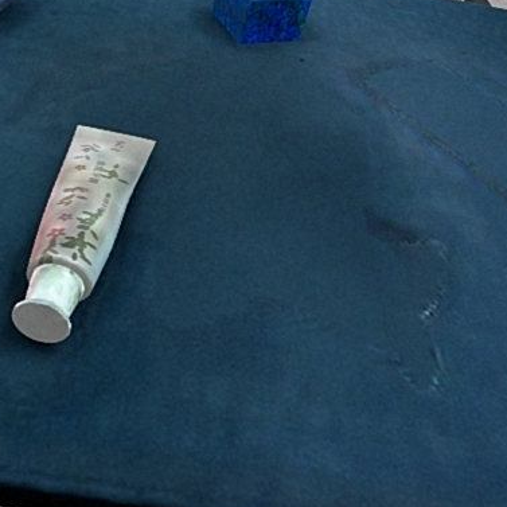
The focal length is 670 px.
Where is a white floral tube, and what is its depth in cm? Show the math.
Location: (77, 198)
Opposite edges: (51, 195), (120, 223)
Size in the image = √((120 − 51)² + (223 − 195)²) = 74 px
Physical size ≈ 4.3 cm
Distance = focal length × physical size ÷ size in the image = 670 × 4.3 ÷ 74 = 38.9 cm
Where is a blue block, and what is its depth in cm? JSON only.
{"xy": [260, 8], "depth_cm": 57.8}
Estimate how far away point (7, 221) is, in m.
0.383
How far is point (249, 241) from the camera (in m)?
0.404
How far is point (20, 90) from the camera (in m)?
0.484
